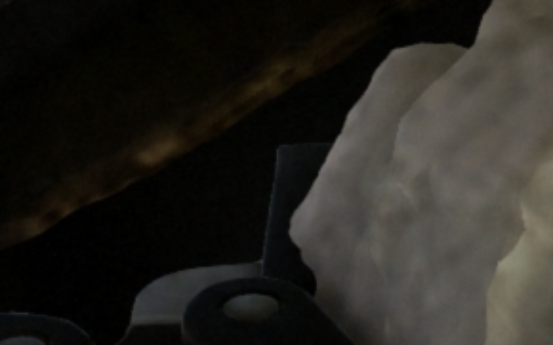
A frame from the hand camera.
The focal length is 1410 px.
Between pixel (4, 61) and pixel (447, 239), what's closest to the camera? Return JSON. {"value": "pixel (447, 239)"}
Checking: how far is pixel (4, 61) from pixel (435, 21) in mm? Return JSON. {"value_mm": 289}
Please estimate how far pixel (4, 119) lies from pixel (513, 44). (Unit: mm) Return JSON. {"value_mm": 640}
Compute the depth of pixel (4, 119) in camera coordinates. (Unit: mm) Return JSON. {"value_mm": 727}
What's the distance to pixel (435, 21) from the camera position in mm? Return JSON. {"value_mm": 882}
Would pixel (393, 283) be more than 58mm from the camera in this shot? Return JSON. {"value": true}
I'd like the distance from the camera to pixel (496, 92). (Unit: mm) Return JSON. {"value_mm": 100}
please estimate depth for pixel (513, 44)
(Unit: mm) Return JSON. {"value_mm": 108}
